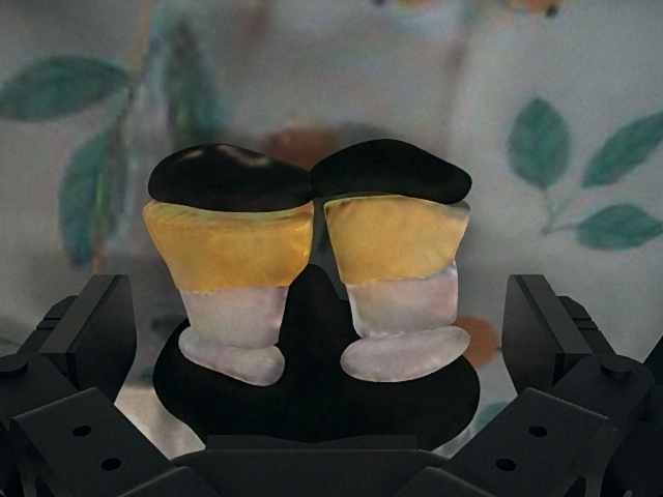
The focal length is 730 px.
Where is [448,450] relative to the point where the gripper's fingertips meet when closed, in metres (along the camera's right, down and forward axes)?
(0.032, 0.038, 0.007)

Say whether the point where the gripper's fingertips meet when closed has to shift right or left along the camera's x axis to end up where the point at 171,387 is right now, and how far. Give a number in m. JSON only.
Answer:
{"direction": "left", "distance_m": 0.034}

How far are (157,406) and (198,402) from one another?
44mm

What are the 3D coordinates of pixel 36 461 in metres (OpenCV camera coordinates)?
(-0.039, 0.028, 0.097)

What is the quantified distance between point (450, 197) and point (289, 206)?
0.035m

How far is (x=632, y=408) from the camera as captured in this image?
11.2cm

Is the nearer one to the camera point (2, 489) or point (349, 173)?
point (2, 489)

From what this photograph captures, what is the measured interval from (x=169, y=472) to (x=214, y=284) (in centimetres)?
7.1

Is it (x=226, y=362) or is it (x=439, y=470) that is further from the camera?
(x=226, y=362)

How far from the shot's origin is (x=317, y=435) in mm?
154

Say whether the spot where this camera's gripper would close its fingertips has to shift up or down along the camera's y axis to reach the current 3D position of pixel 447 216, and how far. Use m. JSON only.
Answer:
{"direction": "up", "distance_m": 0.019}

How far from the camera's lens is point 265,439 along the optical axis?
10.8 cm

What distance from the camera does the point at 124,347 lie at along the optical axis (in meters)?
0.161

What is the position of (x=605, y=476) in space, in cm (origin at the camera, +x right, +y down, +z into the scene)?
(4.6, 3.9, 12.3)

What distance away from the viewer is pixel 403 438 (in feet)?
0.355

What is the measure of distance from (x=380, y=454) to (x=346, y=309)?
7.9 centimetres

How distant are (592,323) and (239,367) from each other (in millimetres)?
75

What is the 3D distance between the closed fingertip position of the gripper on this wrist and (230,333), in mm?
24

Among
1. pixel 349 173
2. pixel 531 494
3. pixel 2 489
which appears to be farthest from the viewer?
pixel 349 173

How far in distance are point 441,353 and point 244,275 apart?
0.046 meters

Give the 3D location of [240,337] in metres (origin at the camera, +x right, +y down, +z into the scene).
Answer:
(-0.020, 0.020, 0.161)

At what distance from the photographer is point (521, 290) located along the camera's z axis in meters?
0.152

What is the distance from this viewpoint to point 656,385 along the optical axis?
4.99 inches

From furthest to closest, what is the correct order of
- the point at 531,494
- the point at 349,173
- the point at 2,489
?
1. the point at 349,173
2. the point at 2,489
3. the point at 531,494

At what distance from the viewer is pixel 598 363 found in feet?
0.406

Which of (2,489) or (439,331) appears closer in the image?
(2,489)

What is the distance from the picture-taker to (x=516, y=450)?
95mm
